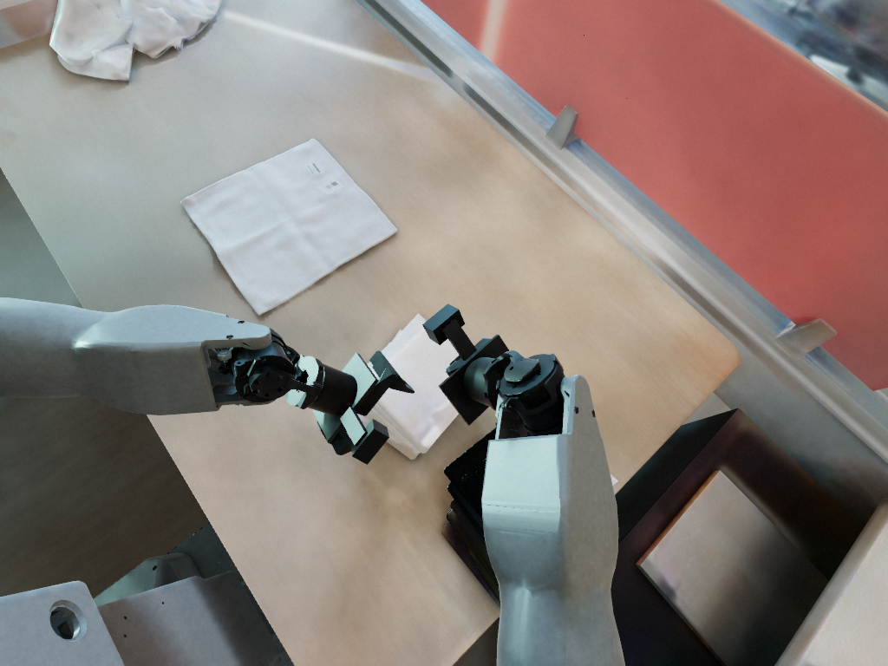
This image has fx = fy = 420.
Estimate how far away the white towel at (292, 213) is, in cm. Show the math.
True size ≈ 30.7 cm
Edge pixels: (219, 260), (350, 177)
Size in the image = √((350 - 219)² + (260 - 177)²) = 155 px
Distance from the camera = focal length · true size / size in the image = 420 · 30.7 / 155 = 83.2 cm
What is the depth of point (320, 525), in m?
0.616
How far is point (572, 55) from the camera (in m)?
0.784
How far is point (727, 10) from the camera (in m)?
0.573
